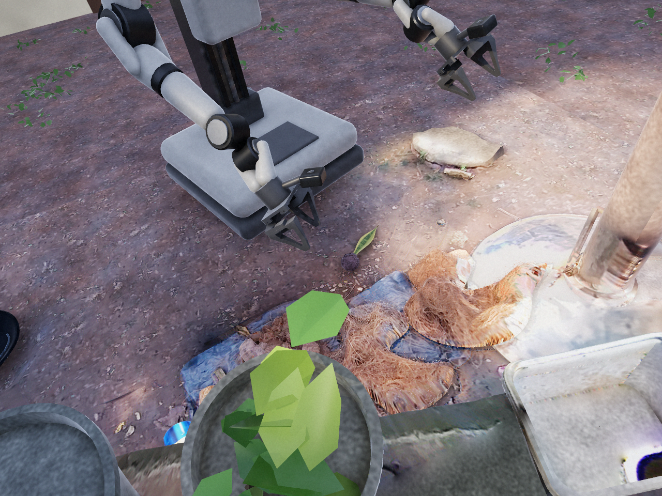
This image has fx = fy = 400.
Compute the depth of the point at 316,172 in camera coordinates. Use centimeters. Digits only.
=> 73.3
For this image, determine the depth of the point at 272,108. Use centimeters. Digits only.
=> 134.6
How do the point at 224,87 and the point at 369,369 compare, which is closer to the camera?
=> point at 369,369
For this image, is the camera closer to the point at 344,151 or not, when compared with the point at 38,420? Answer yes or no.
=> no
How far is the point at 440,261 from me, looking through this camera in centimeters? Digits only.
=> 97.2
